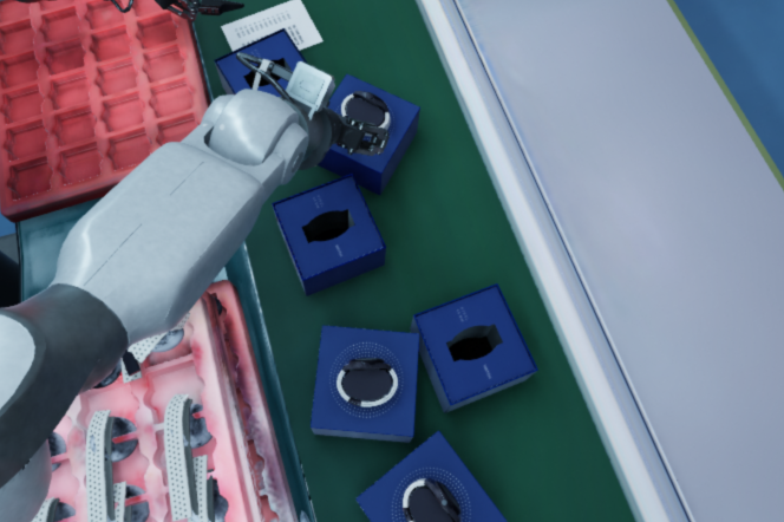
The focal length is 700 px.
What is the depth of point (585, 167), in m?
1.09
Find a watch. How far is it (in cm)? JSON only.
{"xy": [106, 431], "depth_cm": 79.5}
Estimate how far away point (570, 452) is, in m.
0.91
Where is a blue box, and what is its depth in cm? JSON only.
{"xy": [326, 259], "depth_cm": 94.2}
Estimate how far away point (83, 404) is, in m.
0.81
